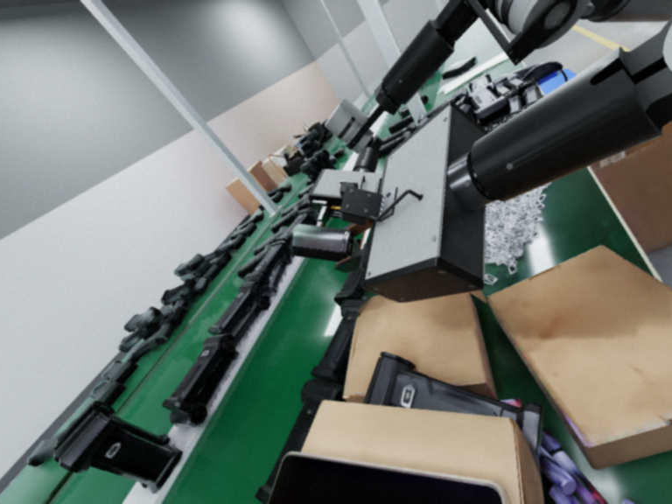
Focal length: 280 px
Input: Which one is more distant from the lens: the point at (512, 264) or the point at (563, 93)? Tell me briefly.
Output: The farther one is the point at (512, 264).
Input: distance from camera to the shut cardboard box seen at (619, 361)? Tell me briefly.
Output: Somewhere near 208 millimetres.
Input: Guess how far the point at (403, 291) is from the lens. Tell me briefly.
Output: Approximately 213 millimetres.
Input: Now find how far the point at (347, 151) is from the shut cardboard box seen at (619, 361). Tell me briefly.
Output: It's about 1581 millimetres.
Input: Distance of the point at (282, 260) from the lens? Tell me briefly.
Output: Its depth is about 864 millimetres.
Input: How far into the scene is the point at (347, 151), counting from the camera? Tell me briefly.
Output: 1634 millimetres, roughly.
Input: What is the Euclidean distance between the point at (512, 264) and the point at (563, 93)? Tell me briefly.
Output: I get 311 millimetres.
